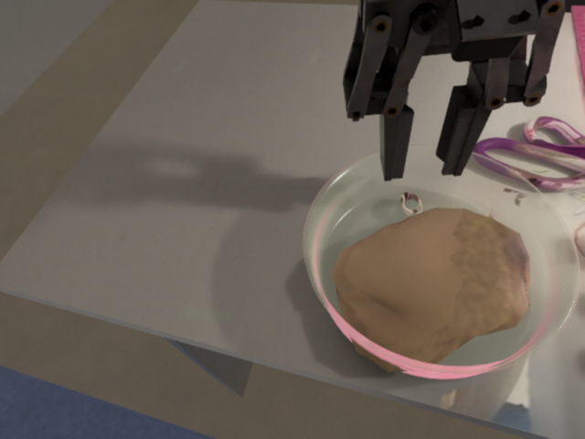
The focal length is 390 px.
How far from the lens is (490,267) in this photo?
25.2 cm

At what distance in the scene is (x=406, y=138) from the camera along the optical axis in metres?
0.235

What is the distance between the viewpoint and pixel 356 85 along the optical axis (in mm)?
198

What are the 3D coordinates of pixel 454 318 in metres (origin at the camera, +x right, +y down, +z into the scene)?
(0.097, 0.059, 0.232)

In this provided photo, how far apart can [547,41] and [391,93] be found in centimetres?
7.2

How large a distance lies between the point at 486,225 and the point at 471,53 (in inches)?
5.97

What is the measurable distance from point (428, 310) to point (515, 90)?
0.133m

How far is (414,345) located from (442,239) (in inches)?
2.94

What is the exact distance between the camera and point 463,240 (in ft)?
0.862

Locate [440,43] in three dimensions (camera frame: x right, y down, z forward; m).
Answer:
(0.070, -0.084, 0.185)

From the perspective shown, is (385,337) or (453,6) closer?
(453,6)

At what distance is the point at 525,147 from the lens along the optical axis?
0.320 metres

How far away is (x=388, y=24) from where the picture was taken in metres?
0.173

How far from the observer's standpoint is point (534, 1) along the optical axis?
0.140 metres

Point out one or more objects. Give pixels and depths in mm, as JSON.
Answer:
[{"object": "ring", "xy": [405, 195], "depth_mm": 305}]

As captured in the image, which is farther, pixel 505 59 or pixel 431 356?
pixel 431 356

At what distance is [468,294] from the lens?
9.41 inches

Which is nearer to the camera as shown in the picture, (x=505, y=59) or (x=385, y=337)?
(x=505, y=59)
